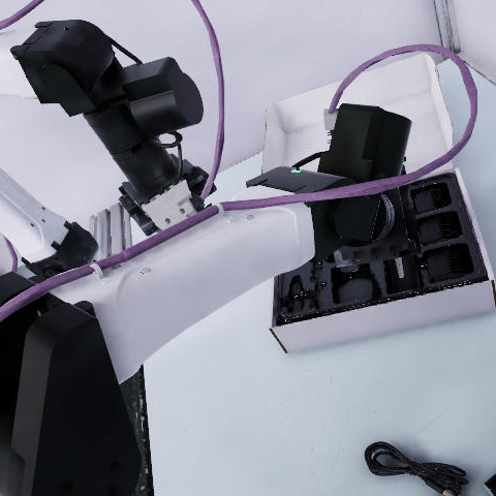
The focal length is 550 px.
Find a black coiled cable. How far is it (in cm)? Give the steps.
Pixel: (431, 477)
Edges: (365, 453), (460, 486)
Apparent span = sqrt((460 - 365)^2 + (486 - 453)^2) = 101 px
True span: about 10.2 cm
Depth = focal length * true span / apparent span = 550 * 10.2 / 101 = 55.5 cm
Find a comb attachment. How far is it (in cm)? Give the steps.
Pixel: (433, 230)
Edges: (420, 234), (456, 225)
Apparent span = sqrt((456 - 420)^2 + (234 - 225)^2) = 37 px
True span: about 4.9 cm
Depth = focal length * true span / apparent span = 550 * 4.9 / 37 = 72.8 cm
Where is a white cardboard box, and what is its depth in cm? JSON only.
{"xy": [427, 311], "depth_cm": 65.3}
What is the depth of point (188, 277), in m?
0.33
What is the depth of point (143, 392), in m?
0.76
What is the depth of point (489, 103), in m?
0.93
